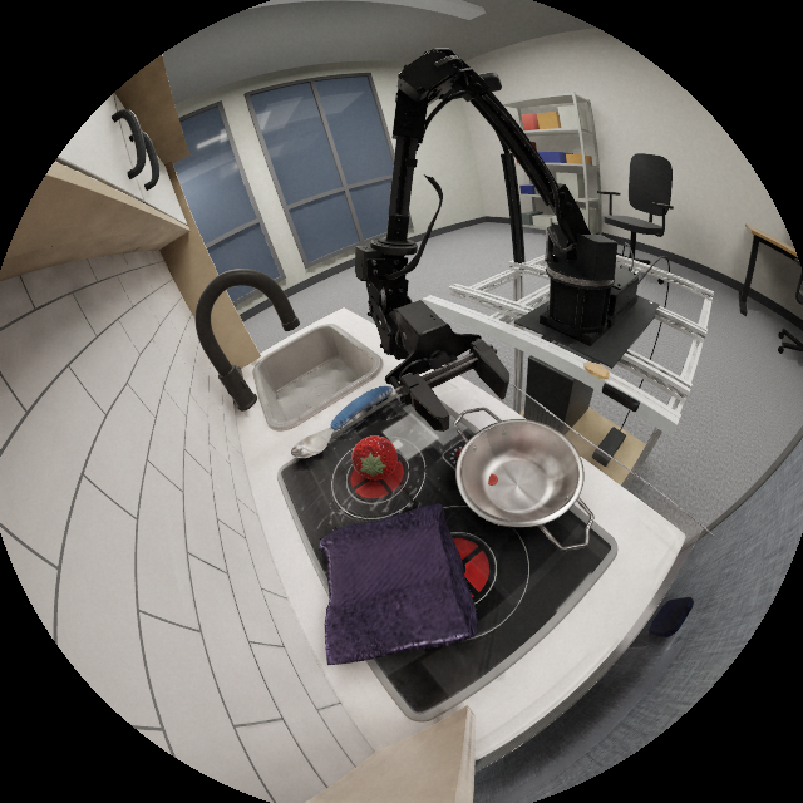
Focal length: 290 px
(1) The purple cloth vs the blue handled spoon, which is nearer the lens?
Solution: The purple cloth.
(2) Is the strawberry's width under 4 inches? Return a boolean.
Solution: True
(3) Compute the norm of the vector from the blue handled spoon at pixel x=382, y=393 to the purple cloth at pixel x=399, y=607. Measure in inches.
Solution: About 8.9 inches.
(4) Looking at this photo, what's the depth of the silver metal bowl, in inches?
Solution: About 9.0 inches.
